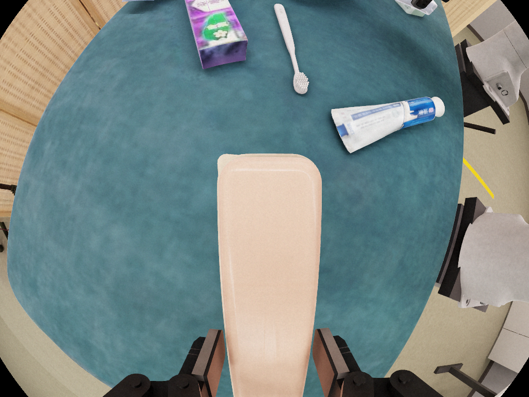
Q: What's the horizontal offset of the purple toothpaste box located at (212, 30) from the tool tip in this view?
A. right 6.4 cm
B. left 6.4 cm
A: B
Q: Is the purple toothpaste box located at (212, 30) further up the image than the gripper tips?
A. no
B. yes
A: B
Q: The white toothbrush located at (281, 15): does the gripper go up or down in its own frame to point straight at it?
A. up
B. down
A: A
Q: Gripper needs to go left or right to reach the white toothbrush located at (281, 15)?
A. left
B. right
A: B
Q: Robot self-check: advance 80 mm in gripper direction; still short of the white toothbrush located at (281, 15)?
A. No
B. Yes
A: B
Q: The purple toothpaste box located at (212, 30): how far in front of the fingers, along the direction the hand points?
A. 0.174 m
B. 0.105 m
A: B
